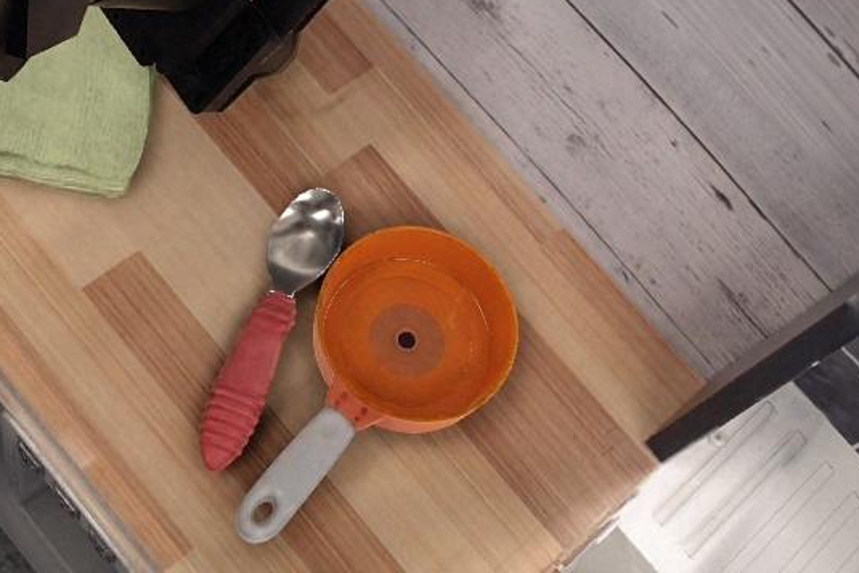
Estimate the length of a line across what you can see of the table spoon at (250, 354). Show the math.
Physical size ≈ 13.5 cm
Edges: (202, 457), (328, 191)
Apparent size = √((328 − 202)² + (457 − 191)²) = 294 px
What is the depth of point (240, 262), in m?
0.60
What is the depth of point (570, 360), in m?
0.63
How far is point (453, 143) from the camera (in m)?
0.66
